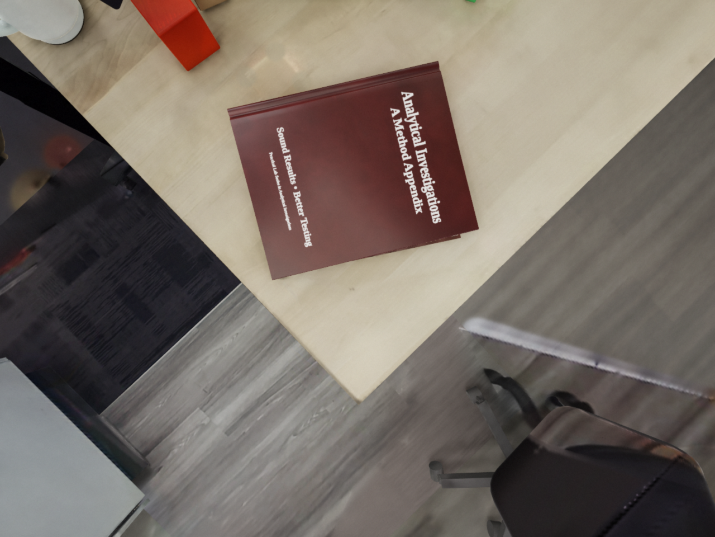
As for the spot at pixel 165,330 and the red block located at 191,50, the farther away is the spot at pixel 165,330.
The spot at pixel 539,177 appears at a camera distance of 34.3 centimeters.
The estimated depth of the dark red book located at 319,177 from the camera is 29.8 centimeters.
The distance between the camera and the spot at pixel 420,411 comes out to 122.6 centimeters.
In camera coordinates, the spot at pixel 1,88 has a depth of 68.0 centimeters.
